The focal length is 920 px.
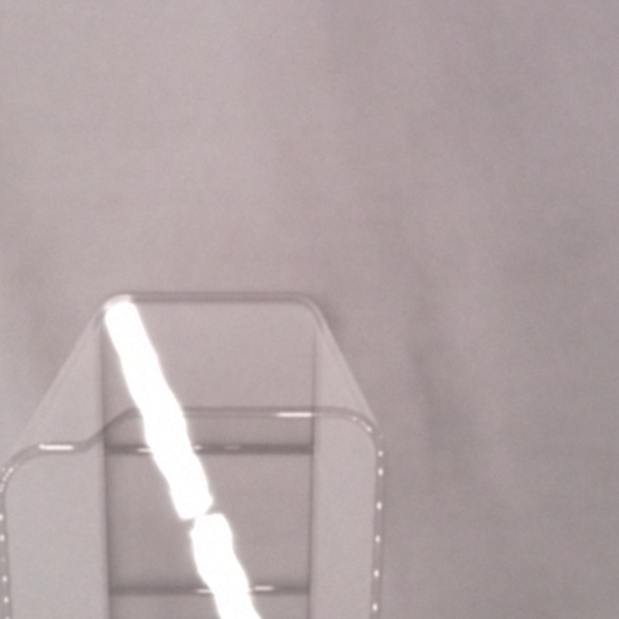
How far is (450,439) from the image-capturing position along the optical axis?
9.72 inches

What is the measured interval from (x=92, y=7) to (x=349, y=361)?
10.8cm

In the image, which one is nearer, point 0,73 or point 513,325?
point 0,73

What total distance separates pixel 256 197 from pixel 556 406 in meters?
0.096

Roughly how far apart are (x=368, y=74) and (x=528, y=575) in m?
0.142

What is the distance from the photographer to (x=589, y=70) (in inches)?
8.88

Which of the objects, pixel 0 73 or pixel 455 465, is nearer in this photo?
pixel 0 73

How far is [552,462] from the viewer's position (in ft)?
0.824

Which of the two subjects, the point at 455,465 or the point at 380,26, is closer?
the point at 380,26

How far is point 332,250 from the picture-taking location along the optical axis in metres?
0.231

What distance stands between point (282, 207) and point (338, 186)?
15mm

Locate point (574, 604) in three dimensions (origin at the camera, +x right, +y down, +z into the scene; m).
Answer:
(0.073, 0.081, 0.263)

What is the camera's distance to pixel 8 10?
20.8 cm

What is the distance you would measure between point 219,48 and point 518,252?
90 mm

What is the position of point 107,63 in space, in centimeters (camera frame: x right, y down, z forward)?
(-4.8, -5.9, 21.4)

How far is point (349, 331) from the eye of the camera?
23.7 cm

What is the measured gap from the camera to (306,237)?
22.9 cm

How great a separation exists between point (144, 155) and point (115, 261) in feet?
0.091

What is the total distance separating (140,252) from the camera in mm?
226

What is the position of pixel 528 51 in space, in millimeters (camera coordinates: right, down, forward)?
(52, -62, 223)

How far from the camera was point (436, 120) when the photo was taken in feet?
0.738
